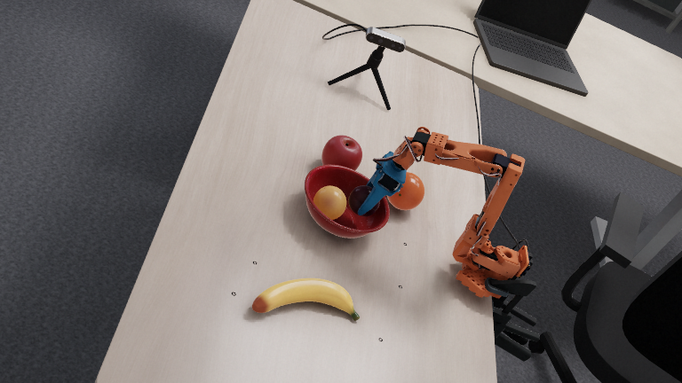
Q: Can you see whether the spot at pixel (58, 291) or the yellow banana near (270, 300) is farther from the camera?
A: The spot at pixel (58, 291).
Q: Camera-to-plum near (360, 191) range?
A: 1.43 m.
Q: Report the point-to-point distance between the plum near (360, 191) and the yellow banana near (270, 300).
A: 0.30 m.
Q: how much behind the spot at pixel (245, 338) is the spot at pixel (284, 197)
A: 0.26 m.
